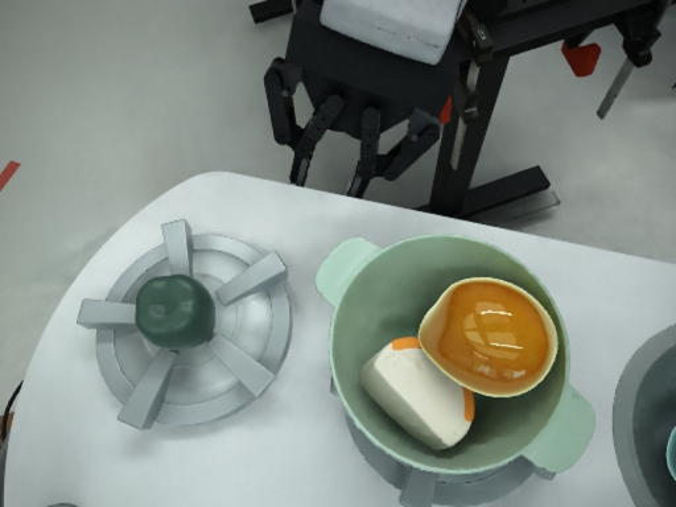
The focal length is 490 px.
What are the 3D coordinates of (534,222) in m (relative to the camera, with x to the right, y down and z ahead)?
(0.531, -0.084, 1.338)

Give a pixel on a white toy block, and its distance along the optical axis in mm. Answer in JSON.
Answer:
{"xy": [403, 367], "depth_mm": 257}

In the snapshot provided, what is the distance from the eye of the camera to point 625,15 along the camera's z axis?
628 mm

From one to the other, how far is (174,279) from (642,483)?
29.7cm

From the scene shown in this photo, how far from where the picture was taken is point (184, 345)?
0.293 m

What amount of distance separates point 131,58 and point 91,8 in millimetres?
325

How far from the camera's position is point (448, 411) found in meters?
0.253

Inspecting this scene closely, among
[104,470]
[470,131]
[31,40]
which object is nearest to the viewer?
[104,470]

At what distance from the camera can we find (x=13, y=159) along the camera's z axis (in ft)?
5.052

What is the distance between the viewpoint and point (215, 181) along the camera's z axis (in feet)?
1.268

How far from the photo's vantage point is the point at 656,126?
1442mm

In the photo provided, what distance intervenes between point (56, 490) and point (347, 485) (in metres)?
0.178

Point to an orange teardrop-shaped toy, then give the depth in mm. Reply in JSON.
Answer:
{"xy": [511, 324], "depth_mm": 232}

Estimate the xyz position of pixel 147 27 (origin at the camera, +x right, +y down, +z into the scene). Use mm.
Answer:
(-676, -802, 1750)

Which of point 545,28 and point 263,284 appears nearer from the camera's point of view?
point 263,284

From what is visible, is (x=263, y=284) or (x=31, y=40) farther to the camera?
(x=31, y=40)

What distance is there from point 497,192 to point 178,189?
110.2cm

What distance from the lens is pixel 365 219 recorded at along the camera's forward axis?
0.366 m

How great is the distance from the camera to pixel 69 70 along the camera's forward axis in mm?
1684

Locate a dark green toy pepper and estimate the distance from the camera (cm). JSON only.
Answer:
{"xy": [184, 312], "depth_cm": 28.1}
